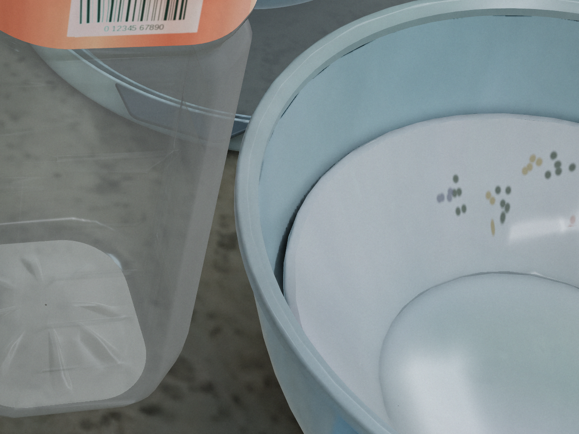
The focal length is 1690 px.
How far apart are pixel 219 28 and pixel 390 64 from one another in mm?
126

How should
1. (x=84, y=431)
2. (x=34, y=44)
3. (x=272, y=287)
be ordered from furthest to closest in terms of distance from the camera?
(x=84, y=431) > (x=272, y=287) > (x=34, y=44)

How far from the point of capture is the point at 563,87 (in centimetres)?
55.4

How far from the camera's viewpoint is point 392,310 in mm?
531

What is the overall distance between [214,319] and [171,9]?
0.555 feet

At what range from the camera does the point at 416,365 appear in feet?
1.703

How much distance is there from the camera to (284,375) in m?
0.437

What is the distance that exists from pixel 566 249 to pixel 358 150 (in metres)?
0.083

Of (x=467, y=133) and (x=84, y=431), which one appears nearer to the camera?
(x=84, y=431)

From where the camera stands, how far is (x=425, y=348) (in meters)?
0.525

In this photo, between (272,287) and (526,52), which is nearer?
(272,287)

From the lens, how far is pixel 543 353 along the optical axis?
0.533 metres

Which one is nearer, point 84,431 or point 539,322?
point 84,431

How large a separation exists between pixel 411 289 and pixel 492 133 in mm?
59

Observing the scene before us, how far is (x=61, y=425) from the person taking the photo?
503mm

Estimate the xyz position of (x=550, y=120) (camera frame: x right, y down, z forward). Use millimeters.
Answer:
(86, -32, 555)

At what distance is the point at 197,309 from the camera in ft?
1.795

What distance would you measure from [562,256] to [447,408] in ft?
0.258

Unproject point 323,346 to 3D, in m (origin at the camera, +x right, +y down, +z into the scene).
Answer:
(0.010, 0.037, 0.482)

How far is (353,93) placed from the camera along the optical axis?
519 mm

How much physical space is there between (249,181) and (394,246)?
3.84 inches

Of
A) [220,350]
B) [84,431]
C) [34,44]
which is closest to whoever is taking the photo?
[34,44]

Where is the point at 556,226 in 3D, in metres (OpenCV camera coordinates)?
(0.088, 0.003, 0.558)
